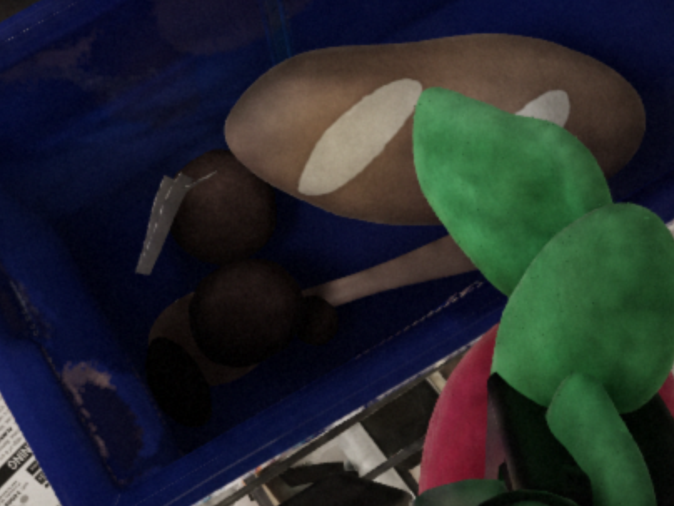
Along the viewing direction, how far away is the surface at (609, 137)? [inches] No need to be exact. 17 inches
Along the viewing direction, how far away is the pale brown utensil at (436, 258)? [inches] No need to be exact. 18 inches
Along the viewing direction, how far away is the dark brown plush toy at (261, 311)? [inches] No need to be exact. 16 inches
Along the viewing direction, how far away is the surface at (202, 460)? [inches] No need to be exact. 13 inches
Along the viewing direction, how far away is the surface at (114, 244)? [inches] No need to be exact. 18 inches
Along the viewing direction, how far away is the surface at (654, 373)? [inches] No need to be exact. 6 inches
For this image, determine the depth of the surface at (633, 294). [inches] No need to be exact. 6 inches
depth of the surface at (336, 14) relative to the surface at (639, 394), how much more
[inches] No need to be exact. 11 inches
